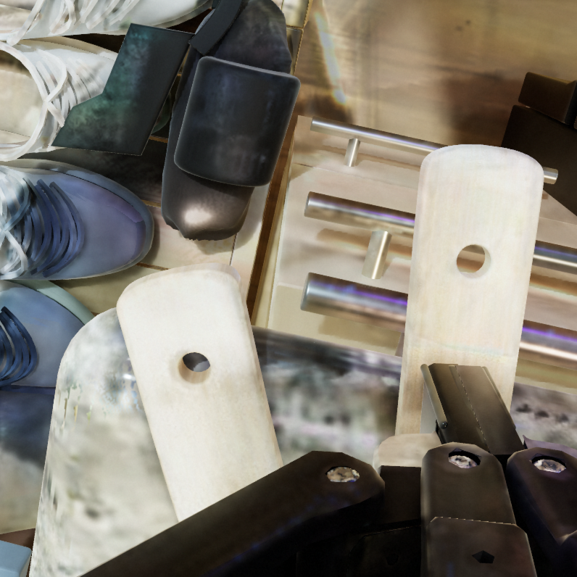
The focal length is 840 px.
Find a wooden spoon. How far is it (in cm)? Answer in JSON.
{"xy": [214, 449], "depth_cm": 18.3}
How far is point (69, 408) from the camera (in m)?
0.194
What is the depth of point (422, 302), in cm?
17.6
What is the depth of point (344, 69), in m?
0.986
